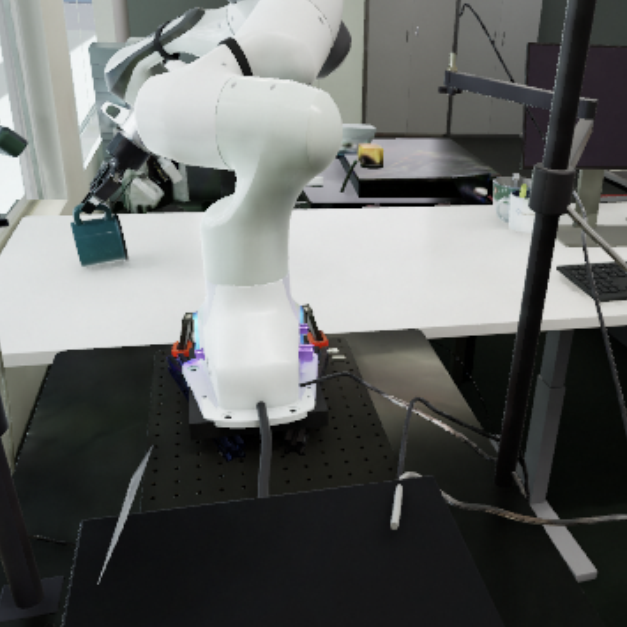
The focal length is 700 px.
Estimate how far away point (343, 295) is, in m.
1.427
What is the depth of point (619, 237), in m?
1.870
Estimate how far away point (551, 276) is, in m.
1.601
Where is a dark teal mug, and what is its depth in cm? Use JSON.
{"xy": [99, 232], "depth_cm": 144.0}
